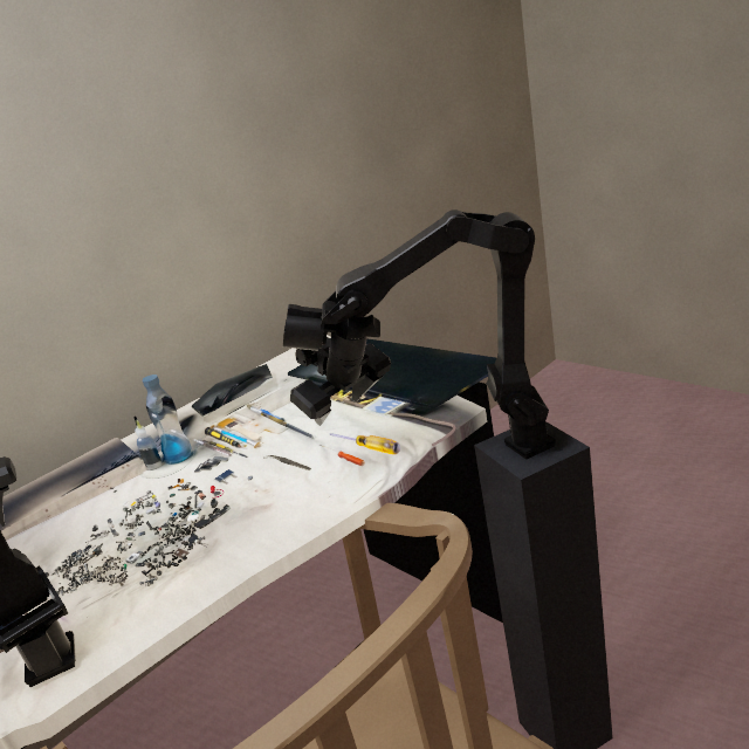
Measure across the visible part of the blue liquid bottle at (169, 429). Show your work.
Actual size ≈ 16.1 cm
Edges: (154, 386), (180, 459)
Size in the image = √((180 - 154)² + (459 - 386)²) = 77 px
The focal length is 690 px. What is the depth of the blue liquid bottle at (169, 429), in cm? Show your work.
Distance = focal length × actual size / size in the image = 690 × 16.1 / 77 = 144.3 cm
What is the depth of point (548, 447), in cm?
116.7
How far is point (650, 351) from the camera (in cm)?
274.2
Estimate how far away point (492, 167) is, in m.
2.542
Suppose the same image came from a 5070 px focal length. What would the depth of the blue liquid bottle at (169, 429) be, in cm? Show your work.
Distance = focal length × actual size / size in the image = 5070 × 16.1 / 77 = 1060.1 cm
